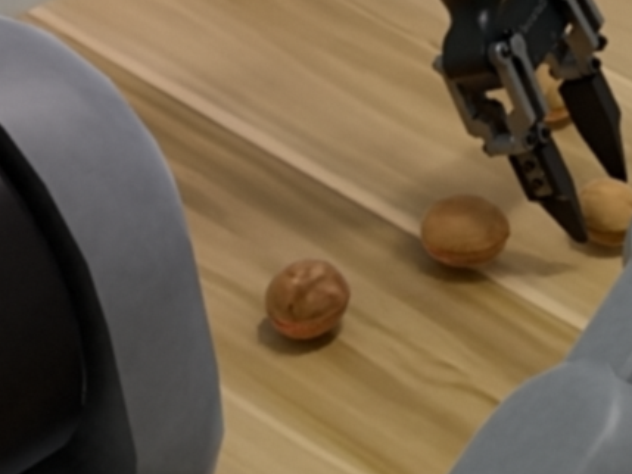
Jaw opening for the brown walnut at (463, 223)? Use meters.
0.04 meters
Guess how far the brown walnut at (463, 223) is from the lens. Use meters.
1.54 meters
